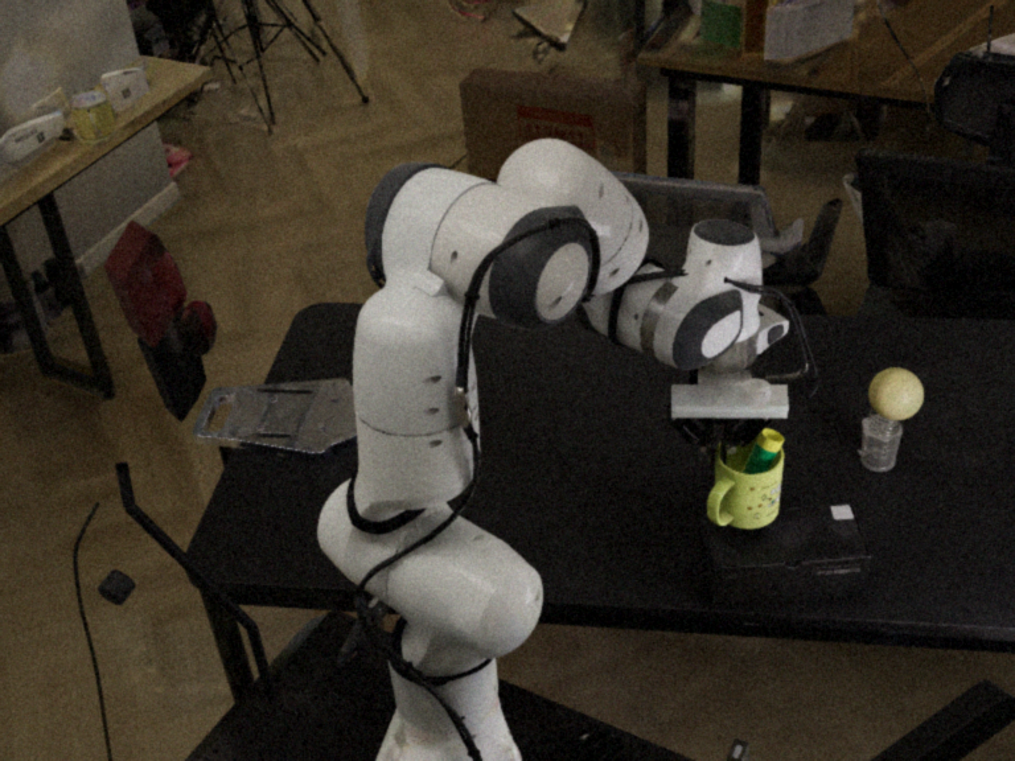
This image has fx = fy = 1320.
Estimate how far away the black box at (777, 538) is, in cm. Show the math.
Physical size ≈ 19.4 cm
Edges: (711, 544), (859, 532)
Size in the image = sqrt((859 - 711)^2 + (544 - 532)^2) = 148 px
Depth = focal length * physical size / size in the image = 1320 * 19.4 / 148 = 173.0 cm
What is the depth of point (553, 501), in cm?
193.1
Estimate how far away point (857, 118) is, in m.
3.43
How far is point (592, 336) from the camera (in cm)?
224.3
